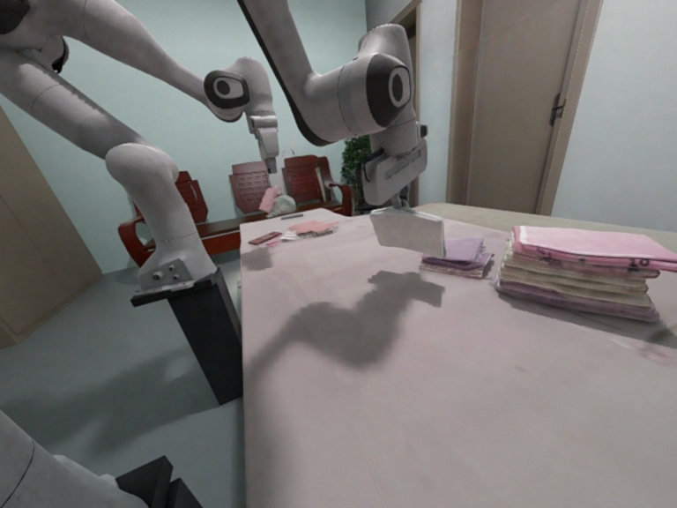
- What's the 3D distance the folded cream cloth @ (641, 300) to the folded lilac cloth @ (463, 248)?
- about 29.1 centimetres
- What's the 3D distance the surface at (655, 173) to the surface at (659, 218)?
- about 24.2 centimetres
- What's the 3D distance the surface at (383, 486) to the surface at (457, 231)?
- about 83.3 centimetres
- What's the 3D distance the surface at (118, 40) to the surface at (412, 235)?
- about 78.4 centimetres
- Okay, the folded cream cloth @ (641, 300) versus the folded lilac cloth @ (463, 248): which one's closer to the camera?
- the folded cream cloth
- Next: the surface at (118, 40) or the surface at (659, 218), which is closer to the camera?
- the surface at (118, 40)
